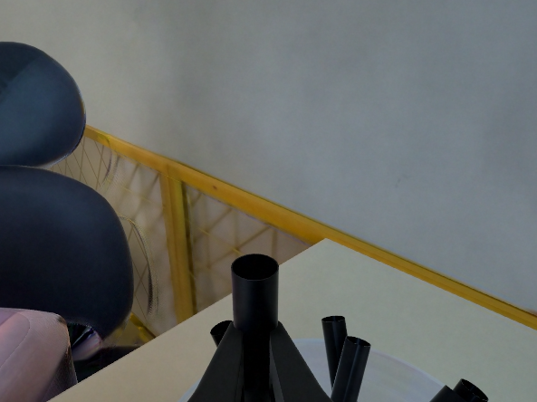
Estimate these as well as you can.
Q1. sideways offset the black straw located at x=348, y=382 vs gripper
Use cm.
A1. right 4.2

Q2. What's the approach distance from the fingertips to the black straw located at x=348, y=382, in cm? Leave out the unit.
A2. 3.7

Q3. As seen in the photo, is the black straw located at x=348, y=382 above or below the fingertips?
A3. below

